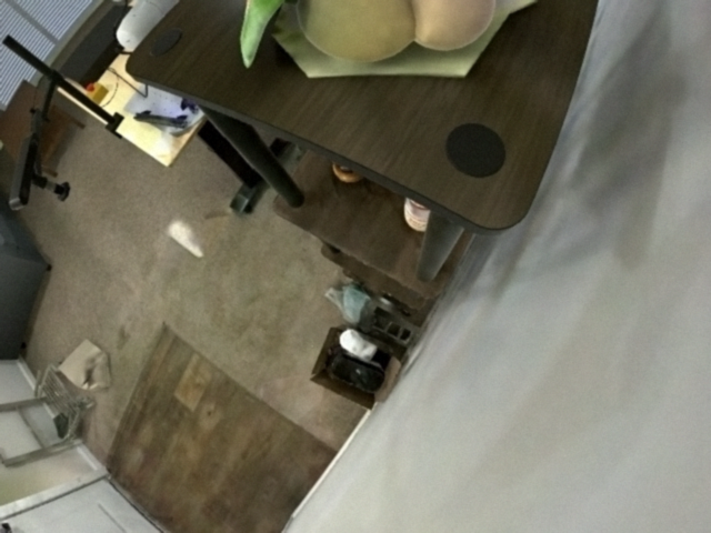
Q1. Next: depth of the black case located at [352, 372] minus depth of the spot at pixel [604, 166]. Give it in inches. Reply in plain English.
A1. By about 36.6 in.

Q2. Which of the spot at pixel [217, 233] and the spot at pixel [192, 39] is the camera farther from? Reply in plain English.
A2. The spot at pixel [217, 233].

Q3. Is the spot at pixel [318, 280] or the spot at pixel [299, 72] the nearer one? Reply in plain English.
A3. The spot at pixel [299, 72], I think.

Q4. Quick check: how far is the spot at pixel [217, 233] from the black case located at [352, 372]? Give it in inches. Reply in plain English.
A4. Straight line: 39.6 in.

